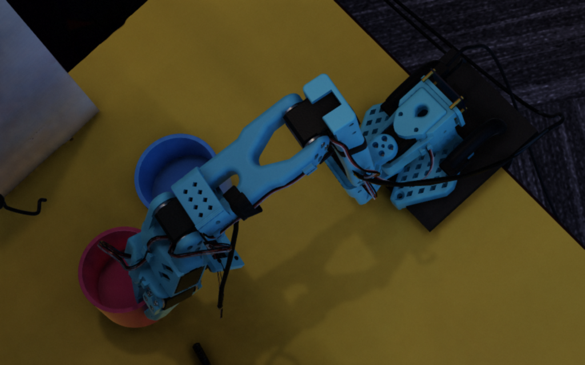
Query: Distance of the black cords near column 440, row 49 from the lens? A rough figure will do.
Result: Around 2.3 metres.
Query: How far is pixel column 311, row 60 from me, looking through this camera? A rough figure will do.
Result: Around 2.2 metres.
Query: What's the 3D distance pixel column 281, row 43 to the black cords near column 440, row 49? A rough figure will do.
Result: Around 0.2 metres.
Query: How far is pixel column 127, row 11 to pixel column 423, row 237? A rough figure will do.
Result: Around 0.4 metres.
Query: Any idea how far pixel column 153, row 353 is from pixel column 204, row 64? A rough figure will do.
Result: Around 0.3 metres.
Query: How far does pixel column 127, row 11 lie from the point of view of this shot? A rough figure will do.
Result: Around 2.2 metres.
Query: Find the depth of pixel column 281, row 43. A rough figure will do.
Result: Around 2.2 metres.
